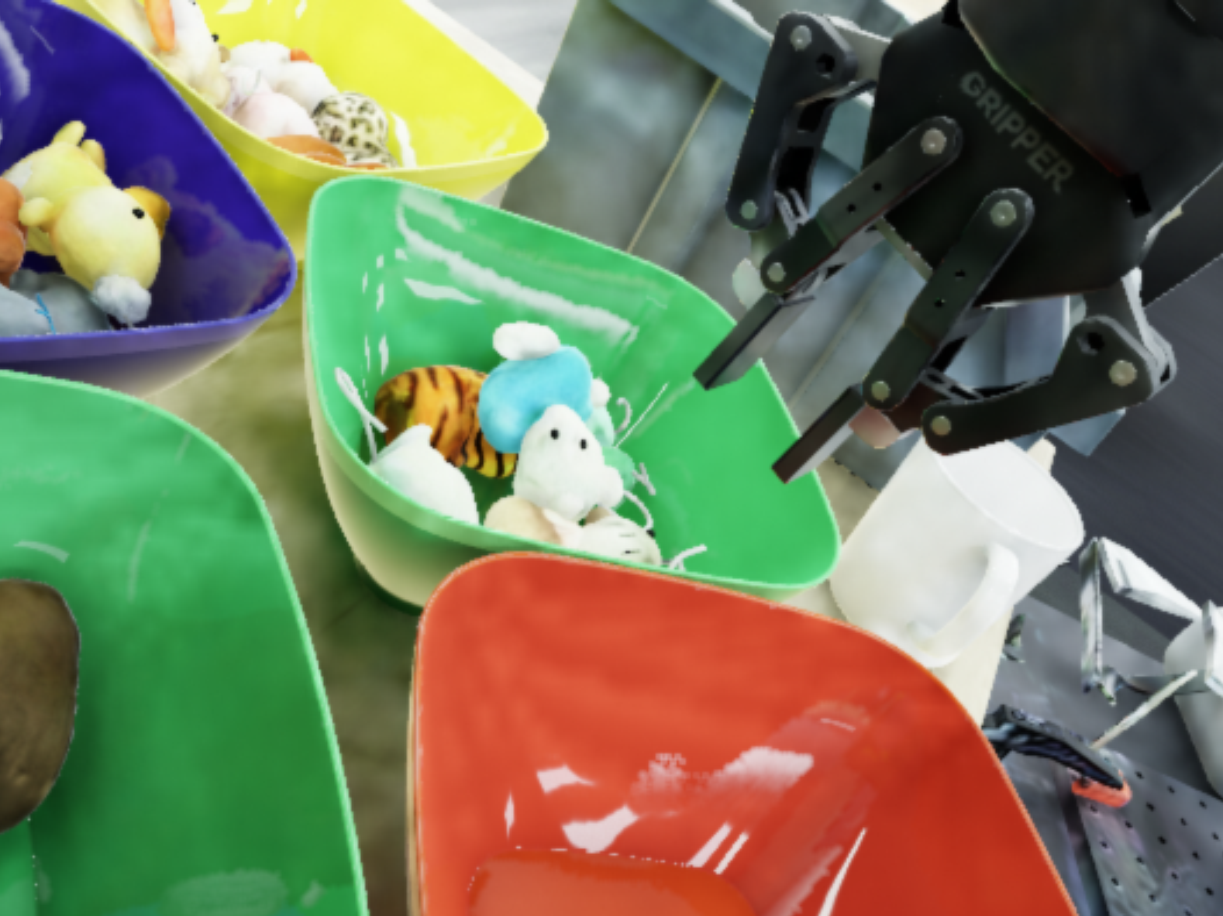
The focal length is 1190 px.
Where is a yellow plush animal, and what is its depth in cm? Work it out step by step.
Location: (61, 212)
Edges: (23, 158), (154, 278)
Apparent span = √((154 - 23)² + (278 - 158)²) = 178 px
Real span ≈ 6.4 cm
Distance from the camera = focal length × real span / apparent span = 1190 × 6.4 / 178 = 42.8 cm
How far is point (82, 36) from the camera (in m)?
0.446
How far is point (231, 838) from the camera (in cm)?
27.0
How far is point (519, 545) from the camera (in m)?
0.343
